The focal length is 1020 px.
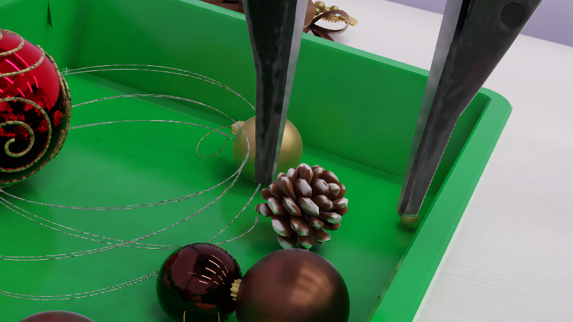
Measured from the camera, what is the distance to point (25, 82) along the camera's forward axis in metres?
0.395

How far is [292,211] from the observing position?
0.411 m

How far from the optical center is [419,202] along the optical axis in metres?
0.305

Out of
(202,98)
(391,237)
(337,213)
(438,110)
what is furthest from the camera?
(202,98)

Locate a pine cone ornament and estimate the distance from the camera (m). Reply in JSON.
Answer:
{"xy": [299, 203], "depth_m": 0.417}

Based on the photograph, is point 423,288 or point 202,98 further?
point 202,98

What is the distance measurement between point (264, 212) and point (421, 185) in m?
0.129

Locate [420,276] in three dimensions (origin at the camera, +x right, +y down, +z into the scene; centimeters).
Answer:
(4.3, 3.7, 32.5)

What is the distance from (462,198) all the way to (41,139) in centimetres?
16.6

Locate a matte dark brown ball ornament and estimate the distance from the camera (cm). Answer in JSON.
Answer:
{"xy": [311, 311], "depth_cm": 33.5}

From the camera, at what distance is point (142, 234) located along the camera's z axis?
0.416m

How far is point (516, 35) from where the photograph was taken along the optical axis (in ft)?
0.882

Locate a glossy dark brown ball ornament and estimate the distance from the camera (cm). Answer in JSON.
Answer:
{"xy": [197, 286], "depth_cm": 34.7}

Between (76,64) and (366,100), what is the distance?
0.161 meters

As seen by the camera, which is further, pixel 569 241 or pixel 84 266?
pixel 569 241

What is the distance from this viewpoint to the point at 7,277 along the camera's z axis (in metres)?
0.371

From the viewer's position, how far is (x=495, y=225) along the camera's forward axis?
50.9 cm

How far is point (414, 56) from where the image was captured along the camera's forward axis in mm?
726

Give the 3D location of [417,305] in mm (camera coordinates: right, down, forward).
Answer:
(40, 44, 310)

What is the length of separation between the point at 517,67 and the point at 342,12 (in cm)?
14.0
